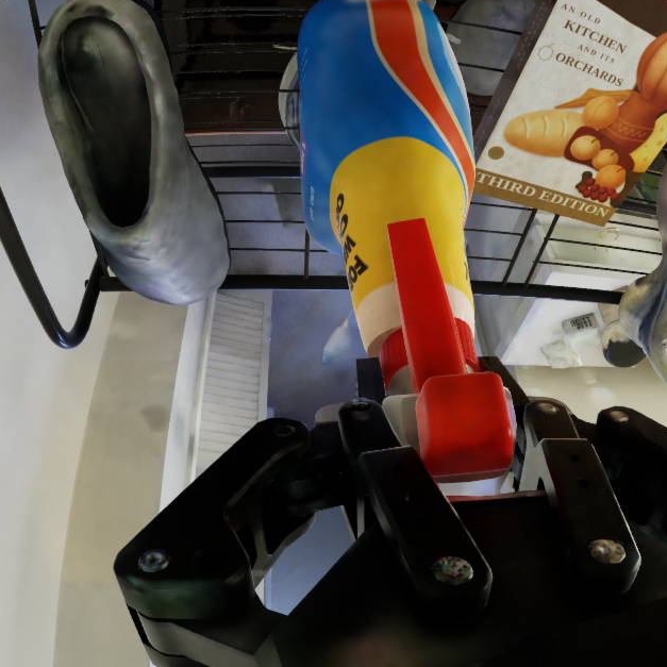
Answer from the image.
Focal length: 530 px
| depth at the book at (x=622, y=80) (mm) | 283 |
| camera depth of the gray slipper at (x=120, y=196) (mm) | 365 |
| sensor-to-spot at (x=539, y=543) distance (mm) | 81 |
